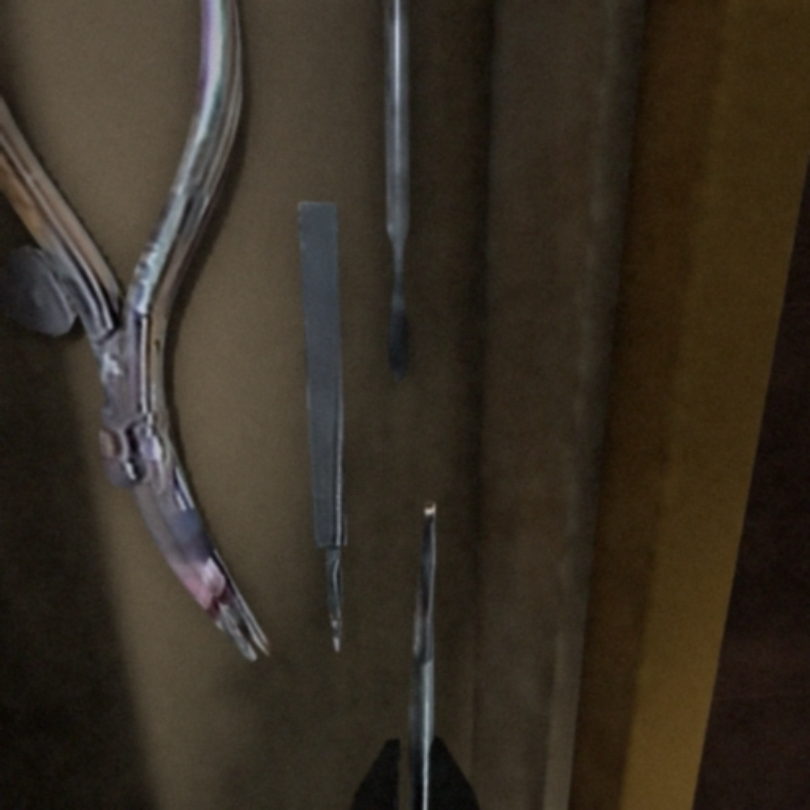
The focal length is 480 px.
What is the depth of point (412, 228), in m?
0.125
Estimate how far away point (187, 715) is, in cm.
15.6
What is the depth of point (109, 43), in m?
0.109
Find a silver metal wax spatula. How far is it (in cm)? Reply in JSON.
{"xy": [399, 73], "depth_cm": 11.1}
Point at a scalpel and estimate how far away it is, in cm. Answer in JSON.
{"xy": [325, 462], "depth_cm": 13.6}
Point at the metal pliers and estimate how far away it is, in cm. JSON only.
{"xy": [86, 288], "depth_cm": 11.1}
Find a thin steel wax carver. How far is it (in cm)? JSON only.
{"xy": [421, 769], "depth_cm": 10.6}
